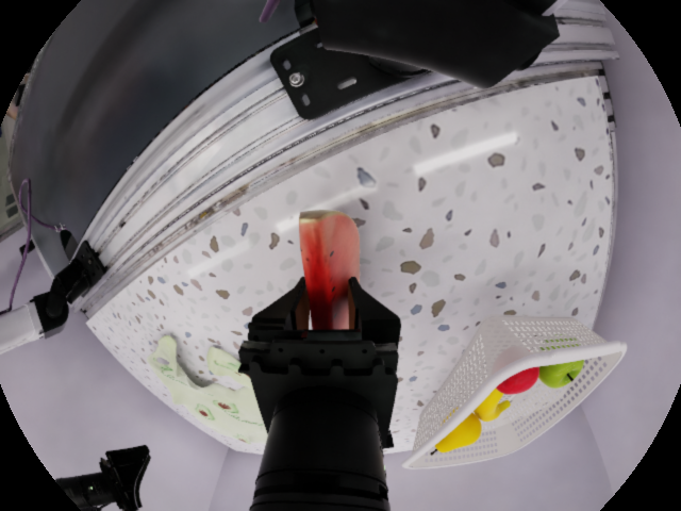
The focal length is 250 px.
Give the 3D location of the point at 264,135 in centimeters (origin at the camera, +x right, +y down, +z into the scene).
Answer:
(-6.8, -10.7, 19.9)

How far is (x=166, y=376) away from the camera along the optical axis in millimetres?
379

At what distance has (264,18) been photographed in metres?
0.096

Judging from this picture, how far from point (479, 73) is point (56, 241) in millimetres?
684

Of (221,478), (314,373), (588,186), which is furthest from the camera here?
(221,478)

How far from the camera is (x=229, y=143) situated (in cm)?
19.6

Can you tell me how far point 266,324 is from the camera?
12.7 centimetres

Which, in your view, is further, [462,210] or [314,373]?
[462,210]

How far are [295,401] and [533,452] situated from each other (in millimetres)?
692

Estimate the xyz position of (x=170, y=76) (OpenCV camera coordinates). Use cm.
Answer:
(-16.5, -17.4, 15.9)

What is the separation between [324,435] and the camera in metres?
0.081

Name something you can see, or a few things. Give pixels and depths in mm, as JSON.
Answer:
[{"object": "light green avocado-print sheet", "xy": [216, 411], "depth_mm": 451}, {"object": "red watermelon slice", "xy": [327, 292], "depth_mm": 161}, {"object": "white plastic basket", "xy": [500, 362], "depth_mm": 188}]

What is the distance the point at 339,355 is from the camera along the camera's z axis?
0.367 feet

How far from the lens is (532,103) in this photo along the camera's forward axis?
150mm

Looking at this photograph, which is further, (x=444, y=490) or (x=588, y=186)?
(x=444, y=490)

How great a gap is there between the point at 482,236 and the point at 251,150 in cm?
23.6

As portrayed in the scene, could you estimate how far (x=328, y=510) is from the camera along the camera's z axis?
5.0 centimetres

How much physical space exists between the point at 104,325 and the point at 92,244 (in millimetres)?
262
